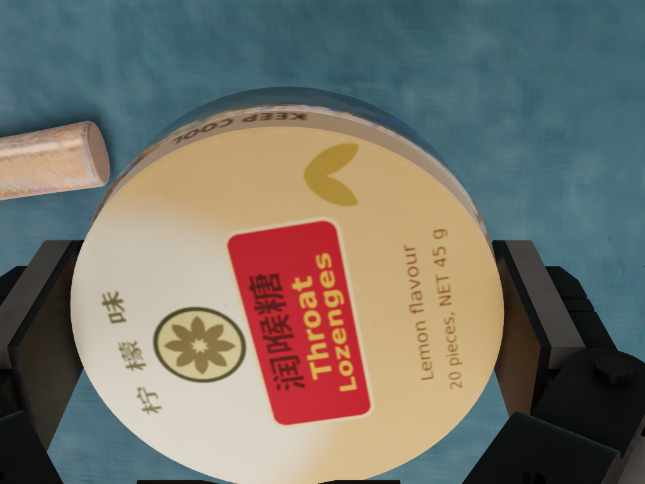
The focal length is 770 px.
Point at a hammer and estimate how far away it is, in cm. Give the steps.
Pixel: (33, 158)
Opposite edges: (47, 129), (56, 192)
Span in pixels = √((56 − 47)² + (192 − 129)²) = 64 px
Physical span ≈ 2.6 cm
Distance = focal length × physical span / span in pixels = 770 × 2.6 / 64 = 31.3 cm
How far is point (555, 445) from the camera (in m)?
0.086
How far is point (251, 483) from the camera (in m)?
0.154
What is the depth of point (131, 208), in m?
0.125
